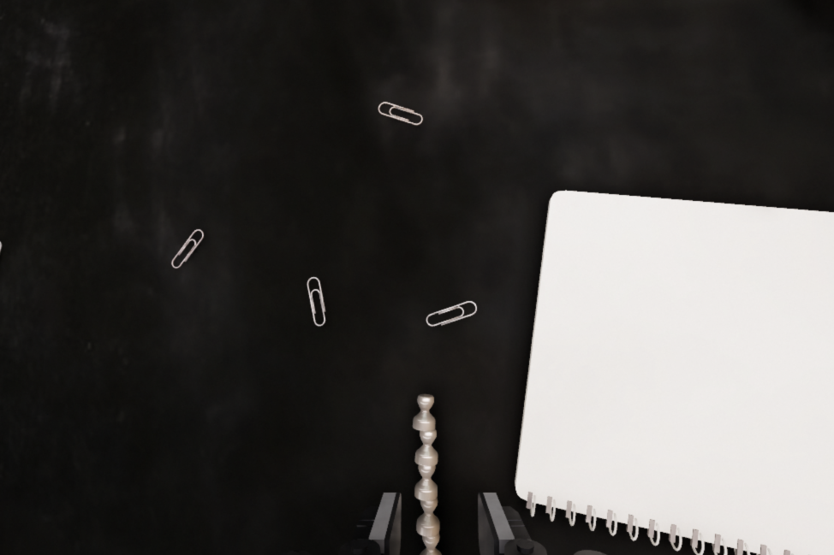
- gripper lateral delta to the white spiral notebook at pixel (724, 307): 126 millimeters to the right
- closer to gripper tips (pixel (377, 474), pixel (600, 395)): pixel (377, 474)
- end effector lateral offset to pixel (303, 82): 77 millimeters to the left
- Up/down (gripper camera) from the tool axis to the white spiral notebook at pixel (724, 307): up
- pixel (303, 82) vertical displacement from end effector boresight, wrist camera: 214 millimeters up
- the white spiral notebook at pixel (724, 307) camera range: 175 millimeters
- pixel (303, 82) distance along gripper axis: 51 millimeters
